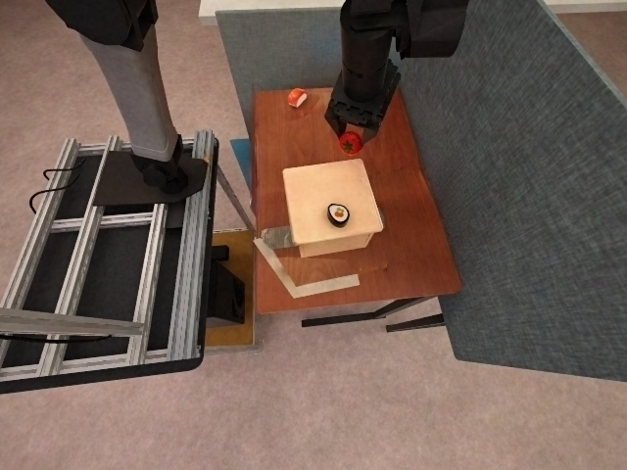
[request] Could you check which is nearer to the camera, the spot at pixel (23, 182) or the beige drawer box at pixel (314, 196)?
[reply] The beige drawer box at pixel (314, 196)
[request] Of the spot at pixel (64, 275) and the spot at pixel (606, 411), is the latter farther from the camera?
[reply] Yes
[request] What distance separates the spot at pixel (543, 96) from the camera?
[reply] Approximately 28.5cm
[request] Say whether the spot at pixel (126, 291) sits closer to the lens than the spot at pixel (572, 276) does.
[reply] No
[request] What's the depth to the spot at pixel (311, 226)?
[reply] Approximately 41.8cm
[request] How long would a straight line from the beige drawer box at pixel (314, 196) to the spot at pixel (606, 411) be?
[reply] Approximately 150.3cm
